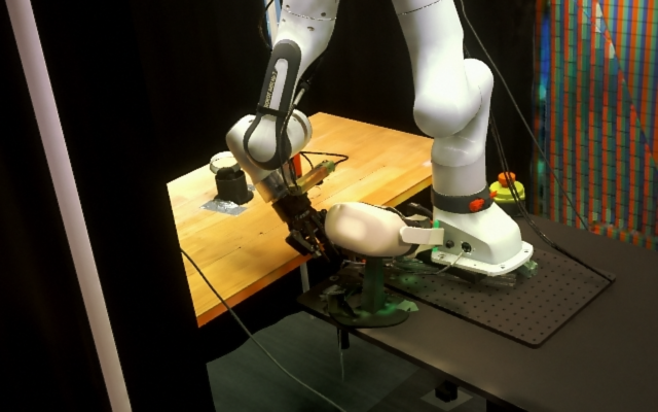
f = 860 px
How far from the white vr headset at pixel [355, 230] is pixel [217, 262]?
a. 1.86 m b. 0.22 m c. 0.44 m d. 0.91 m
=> c
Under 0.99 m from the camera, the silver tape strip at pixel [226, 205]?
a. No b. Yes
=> a
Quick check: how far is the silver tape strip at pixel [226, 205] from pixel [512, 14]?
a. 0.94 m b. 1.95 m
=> a
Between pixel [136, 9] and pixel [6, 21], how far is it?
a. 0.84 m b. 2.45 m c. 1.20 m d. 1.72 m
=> c
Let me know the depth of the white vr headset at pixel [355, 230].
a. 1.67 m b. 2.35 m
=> a
